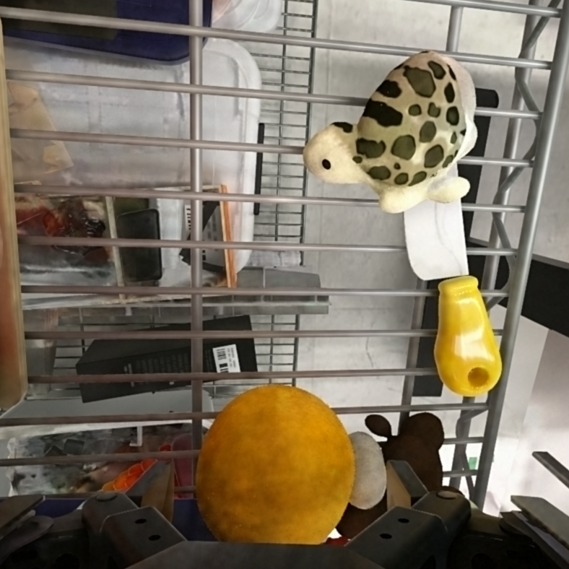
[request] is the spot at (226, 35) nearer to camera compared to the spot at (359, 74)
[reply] Yes.
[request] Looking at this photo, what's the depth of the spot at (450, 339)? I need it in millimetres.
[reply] 201 mm.
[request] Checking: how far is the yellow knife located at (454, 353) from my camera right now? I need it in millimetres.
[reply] 201 mm.
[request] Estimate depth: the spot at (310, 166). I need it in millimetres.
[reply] 174 mm.
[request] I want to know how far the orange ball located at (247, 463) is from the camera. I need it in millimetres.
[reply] 158 mm.
